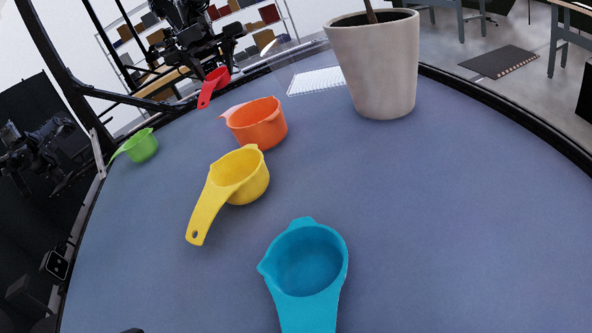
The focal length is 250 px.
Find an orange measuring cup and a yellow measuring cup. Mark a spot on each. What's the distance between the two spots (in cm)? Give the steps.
Orange measuring cup: at (254, 126), depth ≈ 33.2 cm
Yellow measuring cup: at (237, 187), depth ≈ 26.3 cm
Offset in the image plane ≈ 8.0 cm
Depth offset = 33.2 − 26.3 = 6.9 cm
Distance = √(offset in the image plane² + depth offset²) = √(8.0² + 6.9²) = 10.6 cm
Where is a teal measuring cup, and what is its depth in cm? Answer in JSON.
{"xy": [317, 253], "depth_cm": 21.3}
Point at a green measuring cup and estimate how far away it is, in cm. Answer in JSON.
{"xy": [144, 149], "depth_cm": 49.5}
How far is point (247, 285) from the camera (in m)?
0.22
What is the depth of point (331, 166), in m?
0.29
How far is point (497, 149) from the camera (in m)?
0.21
